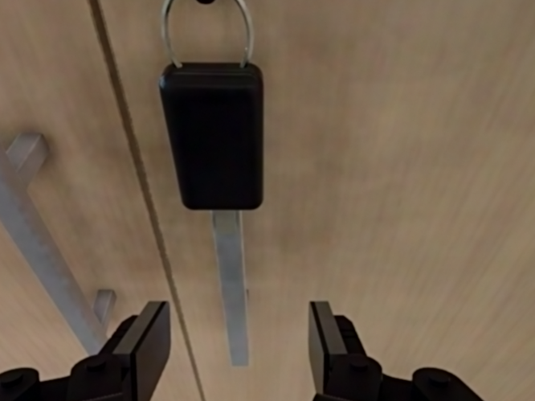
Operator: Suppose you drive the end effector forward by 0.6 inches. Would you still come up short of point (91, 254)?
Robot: yes
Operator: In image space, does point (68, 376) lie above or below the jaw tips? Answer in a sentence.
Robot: In the photo, point (68, 376) is below the jaw tips.
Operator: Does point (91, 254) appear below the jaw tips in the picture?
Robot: No.
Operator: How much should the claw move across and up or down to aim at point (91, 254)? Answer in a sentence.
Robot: Shift it 2.7 inches left and 0.6 inches up.
